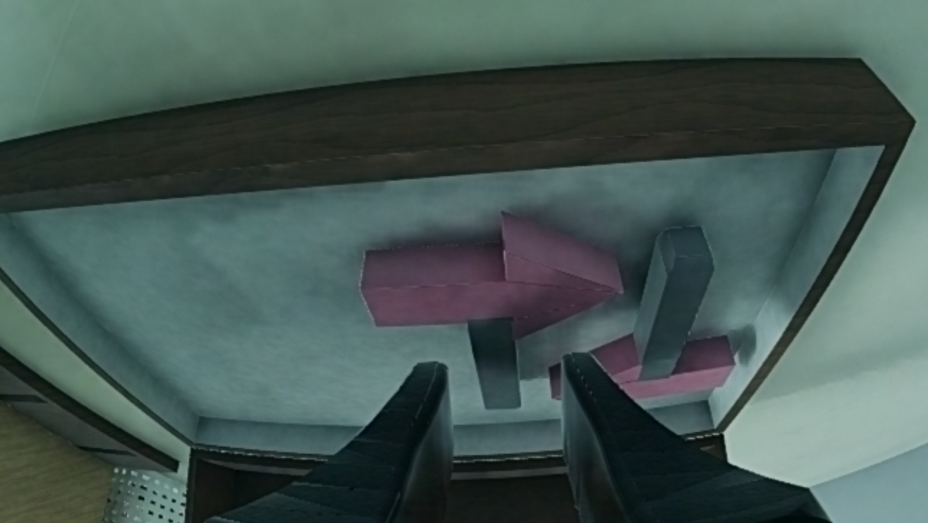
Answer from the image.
**Question:** what's the forward distance to pixel (466,448) from the fingertips along the gripper's axis
Measure in inches.
**Answer:** Approx. 1.6 inches.

**Question:** what's the forward distance to pixel (761,448) from the fingertips along the gripper's axis
Measure in inches.
**Answer:** Approx. 4.4 inches.

**Question:** what's the forward distance to pixel (345,308) from the fingertips along the gripper's axis
Measure in inches.
**Answer:** Approx. 0.4 inches.

**Question:** To point my fingers straight at pixel (345,308), up or down in my image?
**Answer:** Up.

**Question:** You're looking through the wrist camera. How would you move to aim straight at pixel (466,448) in inches?
**Answer:** Left 0.4 inches; down 2.1 inches.

**Question:** Looking at the wrist feed, should the fingers be moved up or down to point at pixel (761,448)?
**Answer:** Down.

